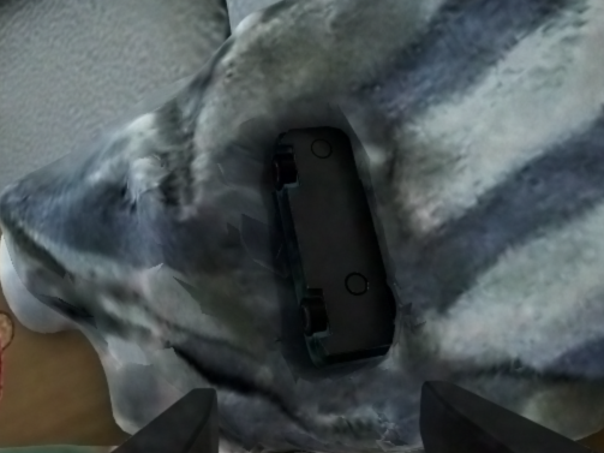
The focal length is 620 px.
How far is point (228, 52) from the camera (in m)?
0.177
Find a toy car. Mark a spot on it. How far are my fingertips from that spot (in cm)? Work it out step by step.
Where the fingertips would meet: pixel (318, 412), depth ≈ 11.2 cm
Toy car: pixel (309, 159), depth ≈ 17.4 cm
Forward = object depth − fingertip depth = 17.4 − 11.2 = 6.2 cm
Right of the fingertips ≈ 0.1 cm
Down from the fingertips ≈ -5.8 cm
Straight-line distance = √(forward² + right² + down²) = √(6.2² + 0.1² + (-5.8)²) = 8.5 cm
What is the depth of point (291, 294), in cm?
17.7
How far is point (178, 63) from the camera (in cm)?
90.0
